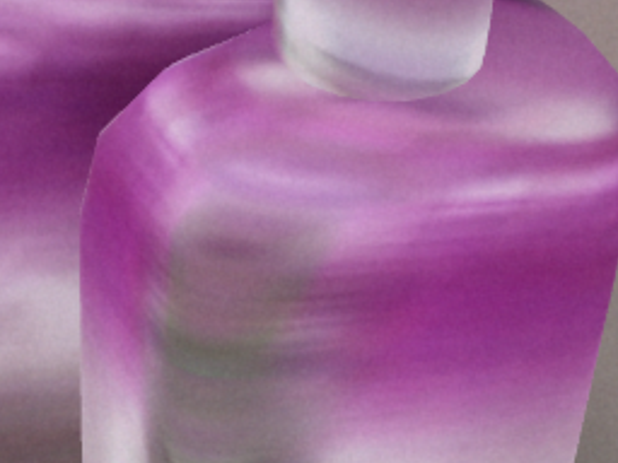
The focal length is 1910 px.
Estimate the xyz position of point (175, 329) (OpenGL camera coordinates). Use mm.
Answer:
(-13, -10, -190)

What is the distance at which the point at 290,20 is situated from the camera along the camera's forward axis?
190mm

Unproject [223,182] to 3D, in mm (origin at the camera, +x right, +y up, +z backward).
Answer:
(-8, 5, -185)

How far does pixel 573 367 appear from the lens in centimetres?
22.7

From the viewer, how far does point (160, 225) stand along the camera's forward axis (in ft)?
0.616

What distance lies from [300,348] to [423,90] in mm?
29

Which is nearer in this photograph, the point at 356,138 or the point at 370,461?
the point at 356,138

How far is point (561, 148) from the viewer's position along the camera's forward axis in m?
0.202

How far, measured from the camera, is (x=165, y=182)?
0.619 feet

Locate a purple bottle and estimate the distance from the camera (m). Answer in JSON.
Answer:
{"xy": [259, 389], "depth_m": 0.197}

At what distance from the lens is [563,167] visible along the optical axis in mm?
204

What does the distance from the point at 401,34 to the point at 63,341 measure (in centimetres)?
7.2

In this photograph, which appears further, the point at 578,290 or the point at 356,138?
the point at 578,290

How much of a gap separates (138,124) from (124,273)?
0.051 feet

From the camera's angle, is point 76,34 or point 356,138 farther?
point 76,34

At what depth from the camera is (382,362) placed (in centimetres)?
20.6

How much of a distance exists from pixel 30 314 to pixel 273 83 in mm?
56

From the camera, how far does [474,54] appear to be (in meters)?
0.192
